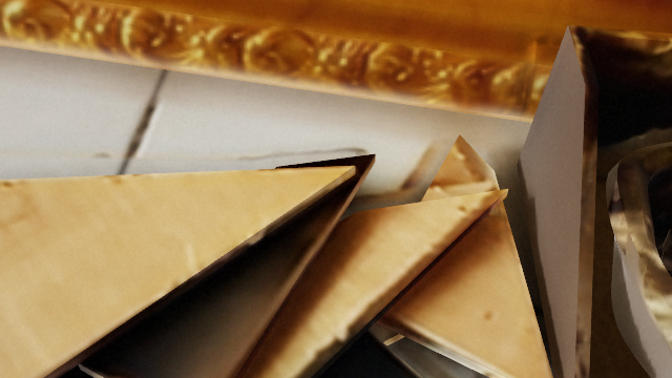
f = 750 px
**Question:** What distance separates the plywood triangle @ (381,251) from the camera in inches? Just the number.
**Answer:** 9

**Question:** The surface at (564,208): less than 4 inches from camera? Answer yes or no.
**Answer:** No.

**Question:** what depth is the surface at (506,91) at
In inches, please. Just the number.
**Answer:** 10

**Question:** What's the depth to the surface at (63,194) in inches? Just the number.
**Answer:** 10

**Question:** Which one is more in the foreground, the surface at (243,365) or the surface at (34,207)?
**Answer:** surface at (243,365)

**Question:** Distance of the surface at (229,59) from the lens in inches? Just the number.
**Answer:** 10

**Question:** Tell me the distance from the viewpoint to the surface at (666,227). In inches, please. Just the number.
**Answer:** 9

**Question:** Estimate how far the surface at (63,194) lies from the plywood triangle @ (381,251) in the physical scene. In inches, please. Just the number.
**Answer:** 4

